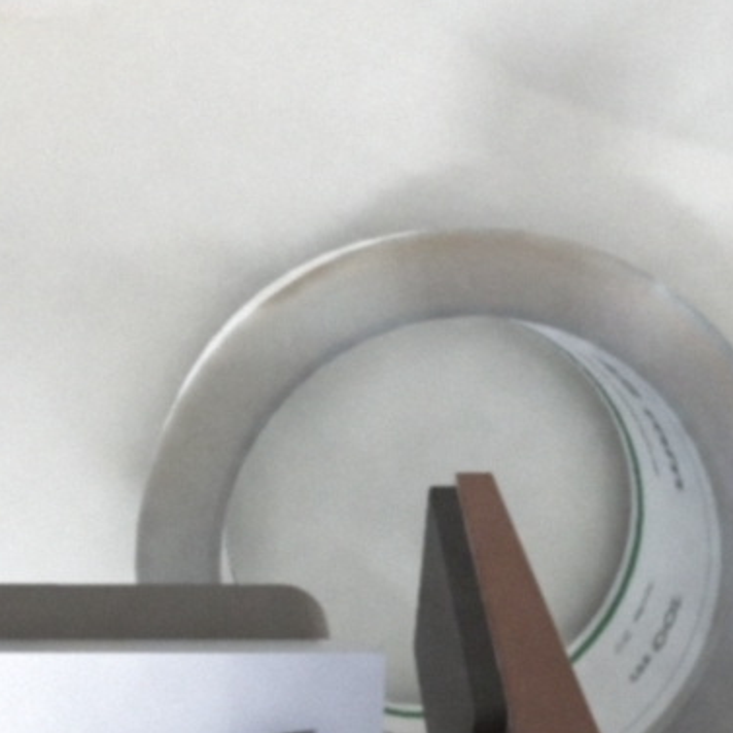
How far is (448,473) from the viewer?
250 millimetres

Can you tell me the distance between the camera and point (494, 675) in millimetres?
121

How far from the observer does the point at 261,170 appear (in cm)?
24.2

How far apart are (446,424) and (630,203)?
0.174ft

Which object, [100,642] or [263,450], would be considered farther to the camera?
[263,450]

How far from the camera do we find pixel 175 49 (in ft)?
0.783

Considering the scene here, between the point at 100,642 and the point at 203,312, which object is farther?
the point at 203,312

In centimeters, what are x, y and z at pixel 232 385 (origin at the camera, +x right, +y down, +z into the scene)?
(-2.0, 0.3, 19.6)

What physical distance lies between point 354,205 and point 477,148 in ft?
0.081

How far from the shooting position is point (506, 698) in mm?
118

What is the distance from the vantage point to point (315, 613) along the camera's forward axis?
75mm

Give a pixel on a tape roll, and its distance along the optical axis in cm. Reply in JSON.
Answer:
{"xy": [726, 444], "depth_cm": 20.4}

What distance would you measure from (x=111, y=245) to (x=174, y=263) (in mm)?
12

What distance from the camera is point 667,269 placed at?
0.251 meters

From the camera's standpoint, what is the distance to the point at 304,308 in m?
0.196

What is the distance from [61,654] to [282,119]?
191mm

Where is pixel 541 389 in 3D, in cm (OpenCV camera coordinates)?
(3.3, 0.5, 25.0)
